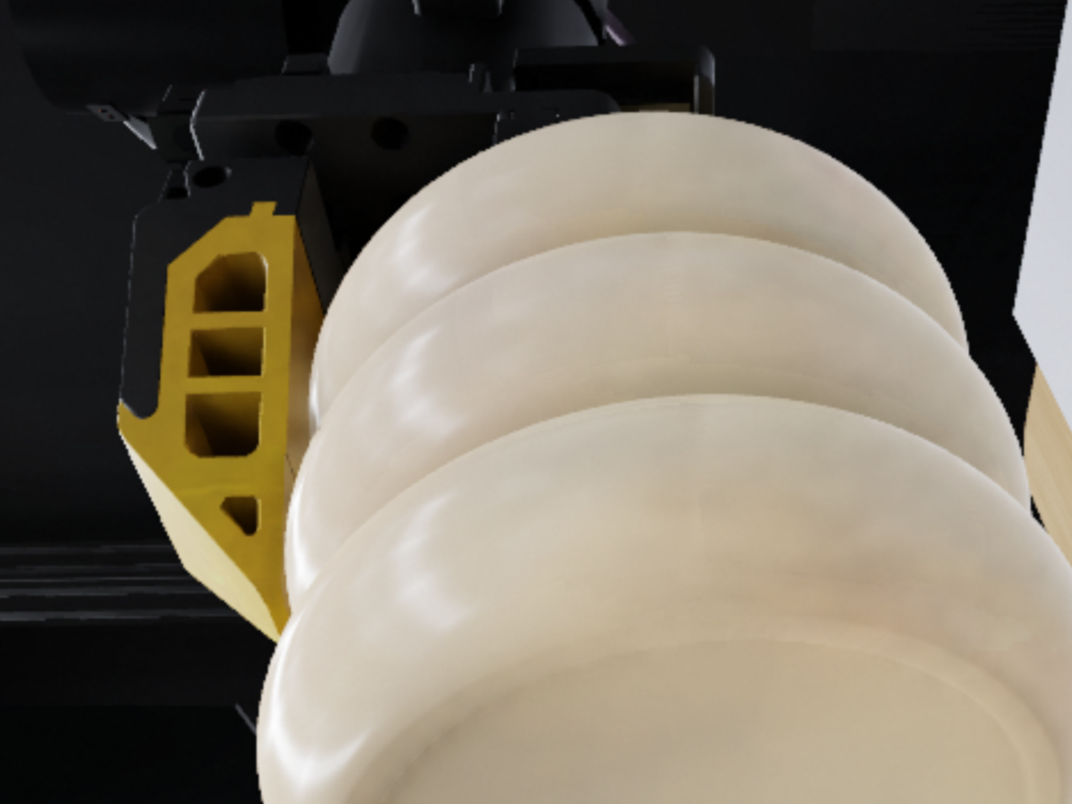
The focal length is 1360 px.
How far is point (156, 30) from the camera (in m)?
0.29
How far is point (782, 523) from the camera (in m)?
0.13
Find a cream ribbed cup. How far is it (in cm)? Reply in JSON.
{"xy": [667, 495], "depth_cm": 13.1}
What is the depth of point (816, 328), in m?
0.16
